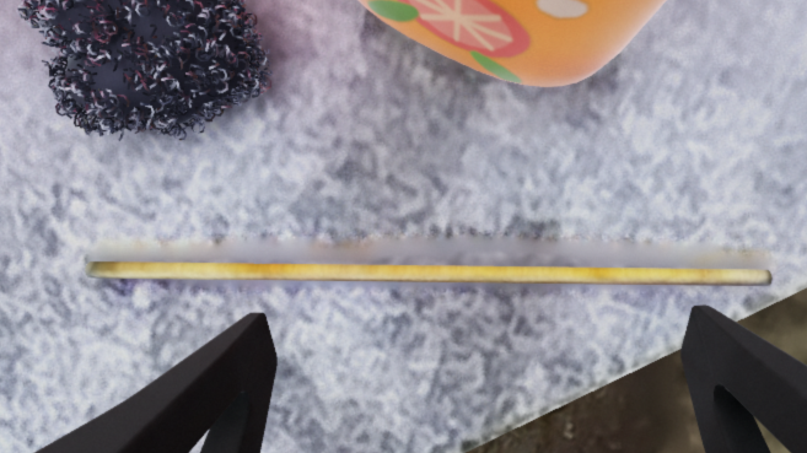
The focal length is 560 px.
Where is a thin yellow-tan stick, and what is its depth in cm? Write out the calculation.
Pixel: (321, 269)
Opposite edges: (85, 269), (772, 278)
Span in the image = √((772 − 85)² + (278 − 269)²) = 687 px
Real span ≈ 23.6 cm
Distance from the camera = focal length × real span / span in the image = 560 × 23.6 / 687 = 19.2 cm
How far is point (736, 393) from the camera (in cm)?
9.1
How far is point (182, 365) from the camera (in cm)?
8.7
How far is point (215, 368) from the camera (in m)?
0.088
